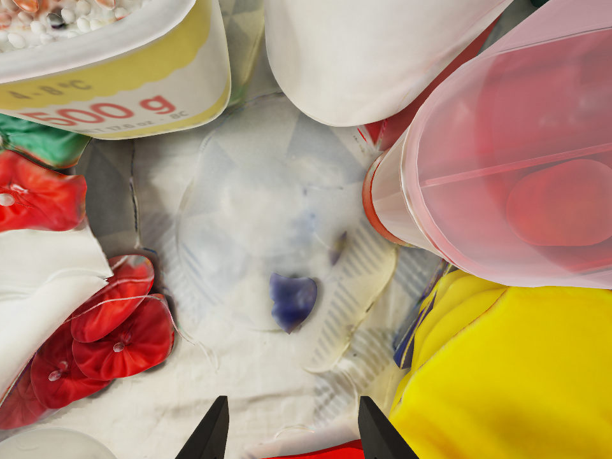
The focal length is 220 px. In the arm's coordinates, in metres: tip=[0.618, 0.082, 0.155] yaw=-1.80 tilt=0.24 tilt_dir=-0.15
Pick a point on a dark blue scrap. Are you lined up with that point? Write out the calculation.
Dark blue scrap: at (304, 289)
Where the gripper would land: (291, 313)
Gap right in the picture ≈ 0.009 m
Gap up in the picture ≈ 0.018 m
Picture right, in the arm's axes = (cos(yaw), sin(yaw)) = (cos(-1.80), sin(-1.80)) = (-0.227, -0.974)
Picture up, in the arm's axes = (-sin(yaw), cos(yaw)) = (0.974, -0.227)
Move = gap right × picture right + gap up × picture up = 0.009 × (-0.227, -0.974) + 0.018 × (0.974, -0.227) = (0.015, -0.013) m
New position = tip + move = (0.618, 0.082) + (0.015, -0.013) = (0.633, 0.069) m
Distance to move = √(0.015² + (-0.013)²) = 0.01985 m
Lined up (within 0.02 m)? 0.01985 < 0.02, so yes
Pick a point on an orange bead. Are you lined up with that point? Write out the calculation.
Orange bead: at (30, 5)
Where the gripper would land: (291, 313)
Gap right in the picture ≈ -0.110 m
Gap up in the picture ≈ 0.160 m
Picture right, in the arm's axes = (cos(yaw), sin(yaw)) = (cos(-1.80), sin(-1.80)) = (-0.227, -0.974)
Picture up, in the arm's axes = (-sin(yaw), cos(yaw)) = (0.974, -0.227)
Move = gap right × picture right + gap up × picture up = -0.110 × (-0.227, -0.974) + 0.160 × (0.974, -0.227) = (0.181, 0.071) m
New position = tip + move = (0.618, 0.082) + (0.181, 0.071) = (0.799, 0.153) m
Distance to move = √(0.181² + 0.071²) = 0.194 m
Lined up (within 0.02 m)? 0.194 ≥ 0.02, so no
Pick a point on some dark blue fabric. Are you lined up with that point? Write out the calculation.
Dark blue fabric: at (406, 358)
Where the gripper would land: (291, 313)
Gap right in the picture ≈ 0.083 m
Gap up in the picture ≈ -0.031 m
Picture right, in the arm's axes = (cos(yaw), sin(yaw)) = (cos(-1.80), sin(-1.80)) = (-0.227, -0.974)
Picture up, in the arm's axes = (-sin(yaw), cos(yaw)) = (0.974, -0.227)
Move = gap right × picture right + gap up × picture up = 0.083 × (-0.227, -0.974) + (-0.031) × (0.974, -0.227) = (-0.049, -0.074) m
New position = tip + move = (0.618, 0.082) + (-0.049, -0.074) = (0.569, 0.008) m
Distance to move = √((-0.049)² + (-0.074)²) = 0.089 m
Lined up (within 0.02 m)? 0.089 ≥ 0.02, so no
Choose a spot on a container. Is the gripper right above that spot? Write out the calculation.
Container: at (427, 235)
Where the gripper would land: (291, 313)
Gap right in the picture ≈ 0.051 m
Gap up in the picture ≈ 0.064 m
Picture right, in the arm's axes = (cos(yaw), sin(yaw)) = (cos(-1.80), sin(-1.80)) = (-0.227, -0.974)
Picture up, in the arm's axes = (-sin(yaw), cos(yaw)) = (0.974, -0.227)
Move = gap right × picture right + gap up × picture up = 0.051 × (-0.227, -0.974) + 0.064 × (0.974, -0.227) = (0.051, -0.064) m
New position = tip + move = (0.618, 0.082) + (0.051, -0.064) = (0.669, 0.018) m
Distance to move = √(0.051² + (-0.064)²) = 0.082 m
Lined up (within 0.02 m)? 0.082 ≥ 0.02, so no
